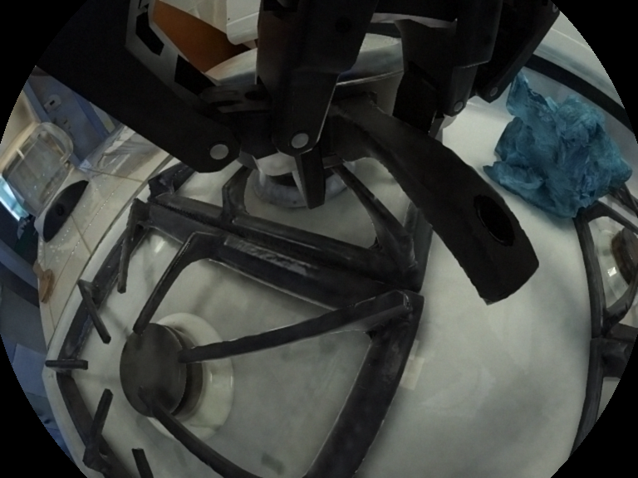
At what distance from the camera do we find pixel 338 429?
0.076m

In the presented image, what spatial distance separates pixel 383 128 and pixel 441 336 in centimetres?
9.9

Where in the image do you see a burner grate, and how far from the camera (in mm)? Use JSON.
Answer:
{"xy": [299, 275], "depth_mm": 119}

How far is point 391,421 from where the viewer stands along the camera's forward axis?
77mm

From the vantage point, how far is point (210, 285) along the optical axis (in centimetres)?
16.9

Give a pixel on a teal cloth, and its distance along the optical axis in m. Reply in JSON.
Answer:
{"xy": [550, 139], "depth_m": 0.083}

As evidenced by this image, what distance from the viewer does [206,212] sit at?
0.524ft

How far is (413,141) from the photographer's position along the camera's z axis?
6.6 centimetres

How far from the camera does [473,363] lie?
8.4cm

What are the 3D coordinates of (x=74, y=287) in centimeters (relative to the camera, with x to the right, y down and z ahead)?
(-28.8, 5.7, 15.4)

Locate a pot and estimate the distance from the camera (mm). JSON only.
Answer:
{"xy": [492, 267], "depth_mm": 42}

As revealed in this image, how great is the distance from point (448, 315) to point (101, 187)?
0.490 m

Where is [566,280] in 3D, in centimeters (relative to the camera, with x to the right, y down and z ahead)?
(17.1, 2.8, 8.9)

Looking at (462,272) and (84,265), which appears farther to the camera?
(84,265)

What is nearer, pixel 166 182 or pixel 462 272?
pixel 462 272

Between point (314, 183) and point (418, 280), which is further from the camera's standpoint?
point (418, 280)

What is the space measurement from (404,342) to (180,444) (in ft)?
0.558

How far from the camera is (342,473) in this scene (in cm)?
6.0

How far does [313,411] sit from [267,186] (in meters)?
0.193

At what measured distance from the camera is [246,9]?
0.190 metres
